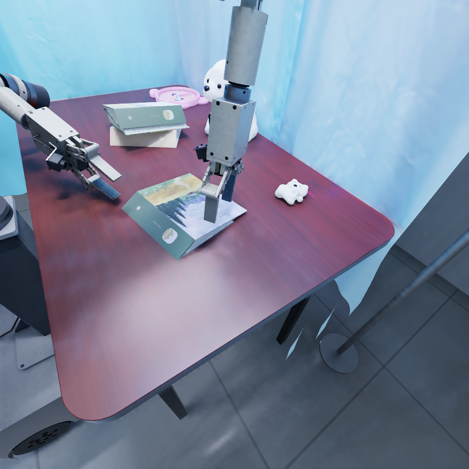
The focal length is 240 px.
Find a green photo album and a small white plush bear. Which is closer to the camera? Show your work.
Green photo album: pixel (122, 120), depth ≈ 61.9 cm
Small white plush bear: pixel (294, 189), depth ≈ 54.3 cm
Compare the depths: 54.3 < 61.9
Closer to the camera: small white plush bear
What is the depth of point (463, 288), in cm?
128.5
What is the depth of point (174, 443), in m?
0.81
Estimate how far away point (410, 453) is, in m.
0.83
